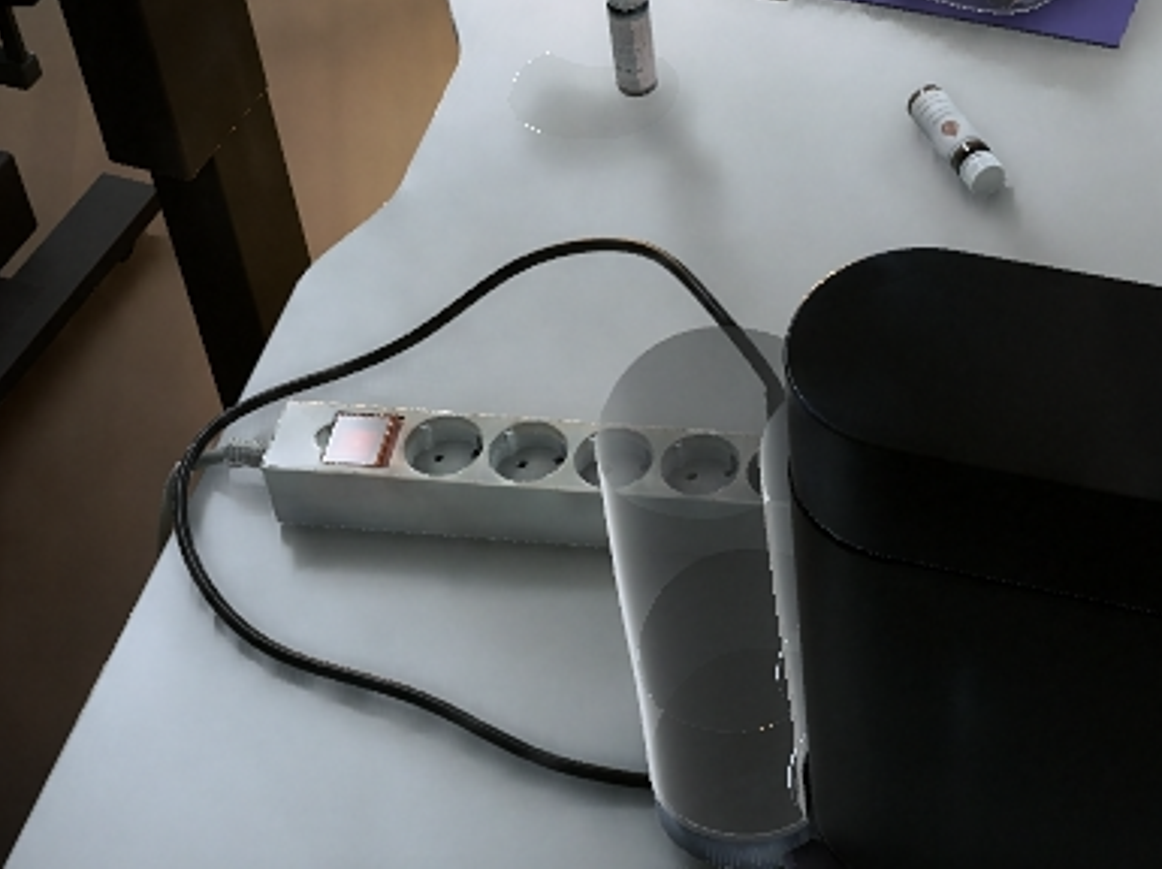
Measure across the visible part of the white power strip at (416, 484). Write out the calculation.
Actual span ~ 6.0 cm
Endpoints: (413, 533), (422, 410)
Span in pixels = sqrt((422 - 413)**2 + (533 - 410)**2) = 123 px
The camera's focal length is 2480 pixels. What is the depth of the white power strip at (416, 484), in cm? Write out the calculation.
Depth = focal length * actual span / span in pixels = 2480 * 6.0 / 123 = 121.0 cm
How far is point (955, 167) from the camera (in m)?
1.38
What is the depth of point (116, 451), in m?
2.26
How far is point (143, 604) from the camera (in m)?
1.18
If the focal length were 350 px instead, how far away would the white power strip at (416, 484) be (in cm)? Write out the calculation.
Depth = focal length * actual span / span in pixels = 350 * 6.0 / 123 = 17.1 cm
